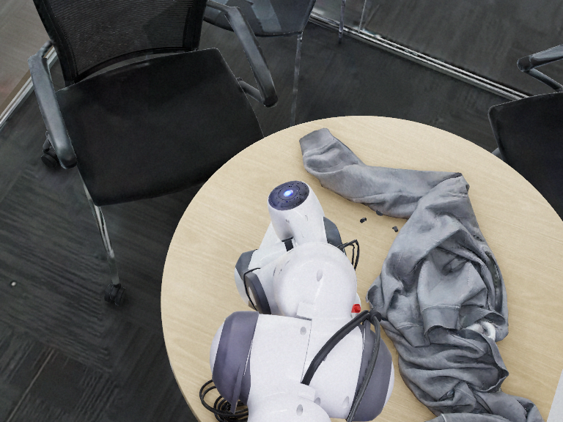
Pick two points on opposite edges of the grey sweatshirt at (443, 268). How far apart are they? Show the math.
Real size ≈ 28.9 cm
Edge pixels: (369, 303), (489, 248)
Size in pixels = √((489 − 369)² + (303 − 248)²) = 132 px
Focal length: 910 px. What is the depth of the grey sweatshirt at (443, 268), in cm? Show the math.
Distance from the camera = focal length × real size / size in pixels = 910 × 28.9 / 132 = 199.2 cm
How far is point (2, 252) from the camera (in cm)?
270.2
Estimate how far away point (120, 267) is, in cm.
270.9
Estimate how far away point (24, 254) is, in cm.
270.4
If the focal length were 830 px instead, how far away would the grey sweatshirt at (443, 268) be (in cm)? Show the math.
Distance from the camera = focal length × real size / size in pixels = 830 × 28.9 / 132 = 181.7 cm
